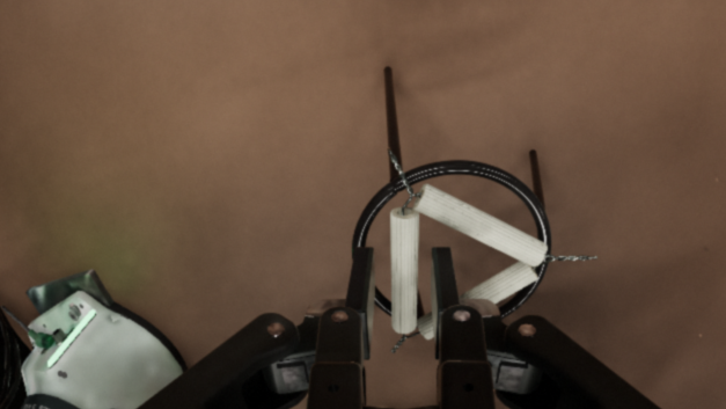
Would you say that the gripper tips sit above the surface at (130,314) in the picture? Yes
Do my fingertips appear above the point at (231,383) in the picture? Yes
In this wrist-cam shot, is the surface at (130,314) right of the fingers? No
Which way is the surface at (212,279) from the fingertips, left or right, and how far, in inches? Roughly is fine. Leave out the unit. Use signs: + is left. 6
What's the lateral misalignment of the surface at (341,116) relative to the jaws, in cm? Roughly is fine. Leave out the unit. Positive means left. 4
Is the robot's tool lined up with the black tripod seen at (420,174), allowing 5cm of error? Yes
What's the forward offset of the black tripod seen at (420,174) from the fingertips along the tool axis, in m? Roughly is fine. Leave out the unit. 0.01
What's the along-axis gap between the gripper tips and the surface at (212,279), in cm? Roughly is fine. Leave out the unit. 14
